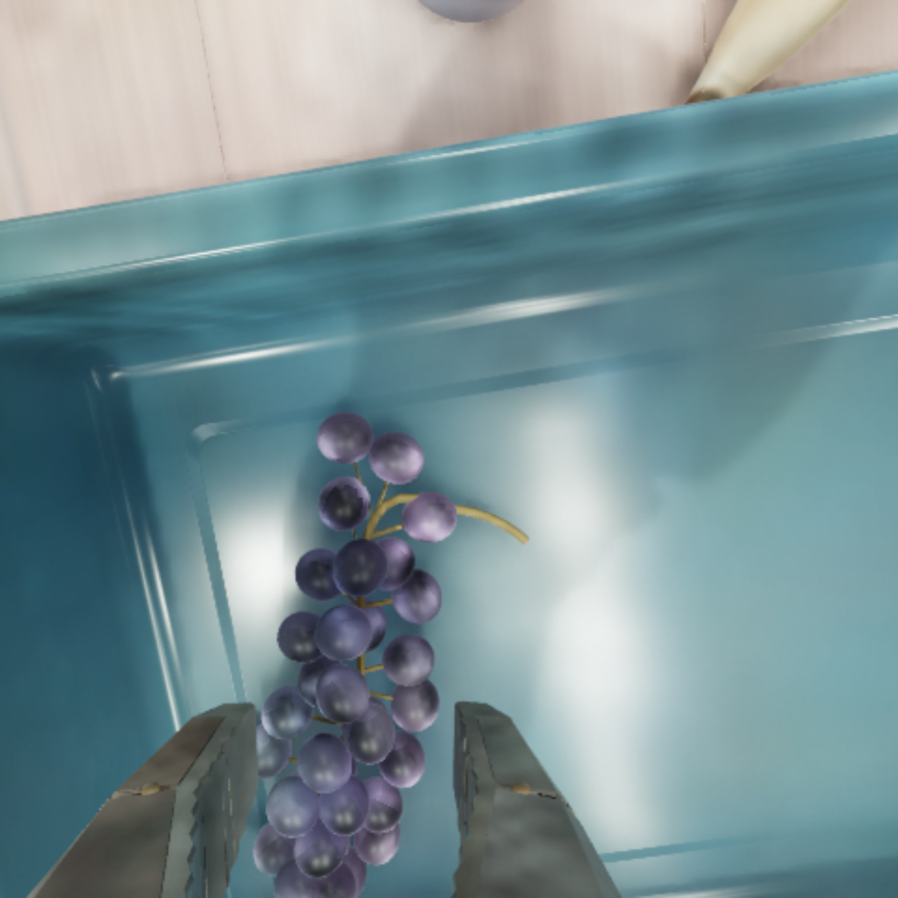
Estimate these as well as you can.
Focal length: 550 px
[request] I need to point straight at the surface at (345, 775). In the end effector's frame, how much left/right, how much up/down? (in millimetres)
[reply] 4 mm left, 27 mm down
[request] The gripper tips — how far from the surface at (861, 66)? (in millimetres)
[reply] 246 mm
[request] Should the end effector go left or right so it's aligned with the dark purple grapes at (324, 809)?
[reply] left
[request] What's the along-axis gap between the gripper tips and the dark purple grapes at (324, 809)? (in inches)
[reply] 0.7 in
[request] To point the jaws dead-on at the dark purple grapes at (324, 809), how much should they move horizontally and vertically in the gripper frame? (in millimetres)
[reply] 10 mm left, 38 mm down
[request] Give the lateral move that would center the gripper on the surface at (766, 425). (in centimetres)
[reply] 13.2 cm right
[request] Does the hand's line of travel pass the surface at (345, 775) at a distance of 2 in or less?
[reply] yes
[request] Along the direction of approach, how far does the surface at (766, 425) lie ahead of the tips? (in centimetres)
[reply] 4.5 cm
